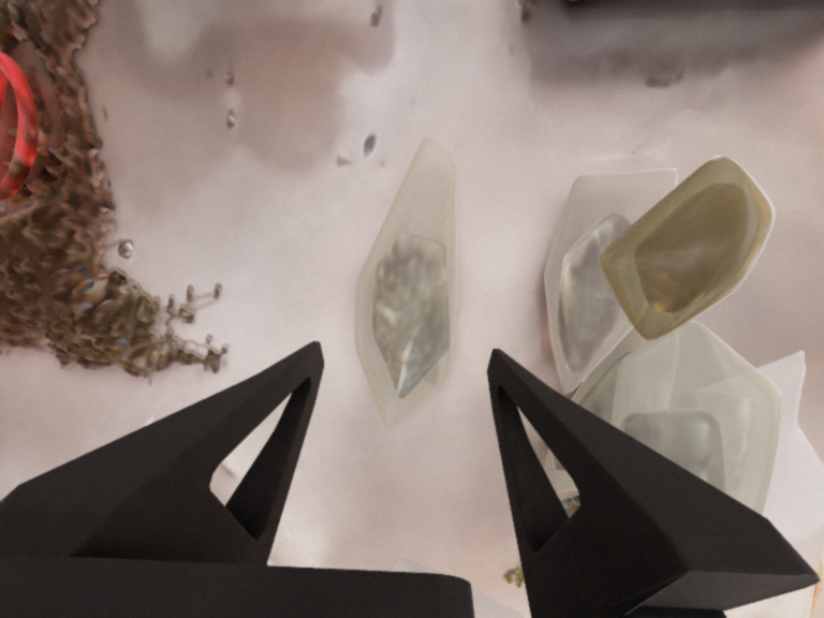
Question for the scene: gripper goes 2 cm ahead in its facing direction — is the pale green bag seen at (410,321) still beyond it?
yes
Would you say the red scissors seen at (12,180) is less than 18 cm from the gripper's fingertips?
no
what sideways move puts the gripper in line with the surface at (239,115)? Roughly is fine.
Roughly 11 cm to the left for the surface at (239,115).
